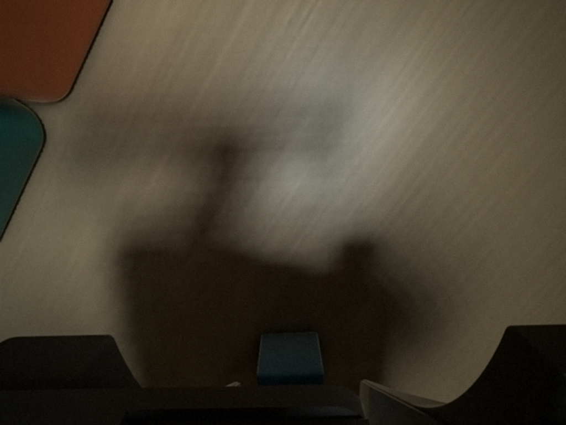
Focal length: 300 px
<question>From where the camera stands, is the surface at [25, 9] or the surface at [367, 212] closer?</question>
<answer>surface at [25, 9]</answer>
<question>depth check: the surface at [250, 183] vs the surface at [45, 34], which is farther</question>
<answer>surface at [250, 183]</answer>
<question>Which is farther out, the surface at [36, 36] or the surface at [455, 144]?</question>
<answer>surface at [455, 144]</answer>
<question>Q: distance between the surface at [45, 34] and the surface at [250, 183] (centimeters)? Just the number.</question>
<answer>8.9</answer>
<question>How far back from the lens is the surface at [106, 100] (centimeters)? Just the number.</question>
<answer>13.3</answer>
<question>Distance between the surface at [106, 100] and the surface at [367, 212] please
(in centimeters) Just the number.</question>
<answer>13.0</answer>
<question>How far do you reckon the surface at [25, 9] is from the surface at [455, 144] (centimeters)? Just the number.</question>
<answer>16.4</answer>
